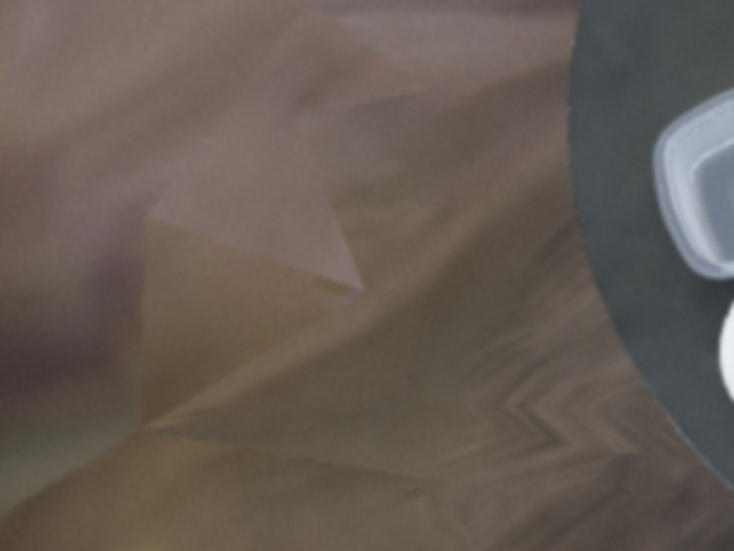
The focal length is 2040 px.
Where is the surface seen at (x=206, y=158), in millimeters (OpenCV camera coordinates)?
(-242, -177, 3094)

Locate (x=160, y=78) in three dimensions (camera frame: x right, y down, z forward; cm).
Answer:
(-32.0, -30.6, 317.6)

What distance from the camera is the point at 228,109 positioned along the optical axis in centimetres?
310.4

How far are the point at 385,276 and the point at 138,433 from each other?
433 millimetres

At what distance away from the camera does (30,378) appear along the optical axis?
10.198ft

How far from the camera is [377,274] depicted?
2909 mm

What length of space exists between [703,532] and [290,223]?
0.783 m

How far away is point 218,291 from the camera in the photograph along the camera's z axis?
301.3 centimetres

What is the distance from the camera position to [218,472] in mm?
2922

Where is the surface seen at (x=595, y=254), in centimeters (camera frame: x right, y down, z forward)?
(21.9, -2.0, 195.3)

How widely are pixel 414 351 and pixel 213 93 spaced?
561 millimetres

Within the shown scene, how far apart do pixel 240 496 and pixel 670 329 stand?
44.40 inches

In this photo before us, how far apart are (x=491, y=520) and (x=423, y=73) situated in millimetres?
674

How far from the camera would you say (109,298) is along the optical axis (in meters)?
3.091

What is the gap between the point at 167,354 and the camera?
3018mm

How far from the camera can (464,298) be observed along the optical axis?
283.9 cm

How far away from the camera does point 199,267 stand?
9.975 ft
